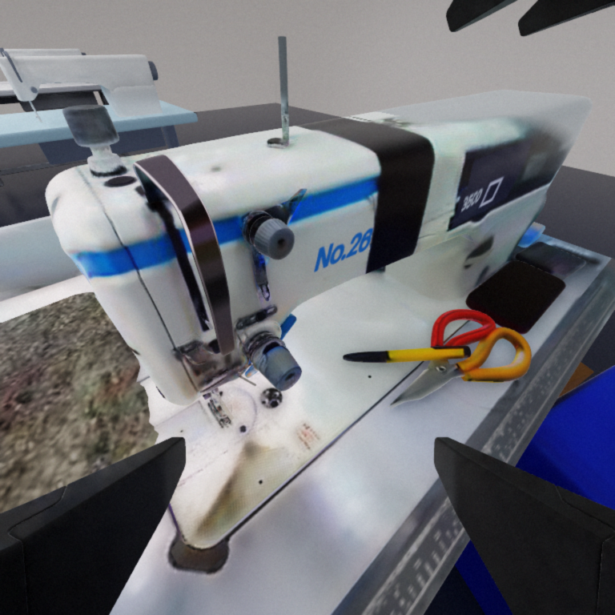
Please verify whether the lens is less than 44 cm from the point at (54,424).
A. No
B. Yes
B. Yes
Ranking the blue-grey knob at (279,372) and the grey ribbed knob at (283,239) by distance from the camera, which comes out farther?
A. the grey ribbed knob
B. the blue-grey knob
B. the blue-grey knob
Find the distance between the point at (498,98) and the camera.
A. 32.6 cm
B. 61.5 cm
A. 32.6 cm
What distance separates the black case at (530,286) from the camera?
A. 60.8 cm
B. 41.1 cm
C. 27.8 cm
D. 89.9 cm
B. 41.1 cm
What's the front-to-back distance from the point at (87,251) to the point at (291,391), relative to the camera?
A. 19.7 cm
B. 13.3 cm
A. 19.7 cm
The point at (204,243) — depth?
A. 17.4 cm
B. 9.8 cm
B. 9.8 cm
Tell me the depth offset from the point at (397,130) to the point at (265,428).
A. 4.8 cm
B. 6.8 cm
B. 6.8 cm
